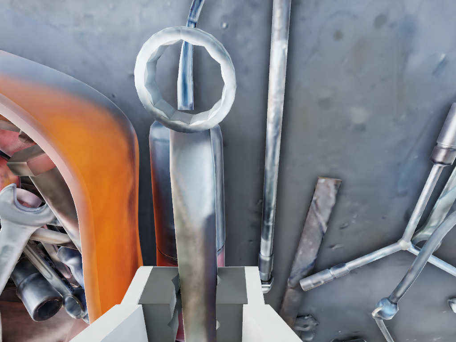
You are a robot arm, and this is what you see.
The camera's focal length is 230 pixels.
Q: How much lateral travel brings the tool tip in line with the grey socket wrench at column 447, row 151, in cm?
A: 19.3 right
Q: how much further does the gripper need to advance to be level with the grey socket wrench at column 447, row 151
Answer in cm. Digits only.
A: 11.8
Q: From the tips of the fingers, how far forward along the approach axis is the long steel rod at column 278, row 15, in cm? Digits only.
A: 12.2
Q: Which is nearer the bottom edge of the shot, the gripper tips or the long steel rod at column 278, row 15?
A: the gripper tips
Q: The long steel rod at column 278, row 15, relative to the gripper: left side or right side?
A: right
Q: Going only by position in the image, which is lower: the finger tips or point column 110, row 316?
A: point column 110, row 316
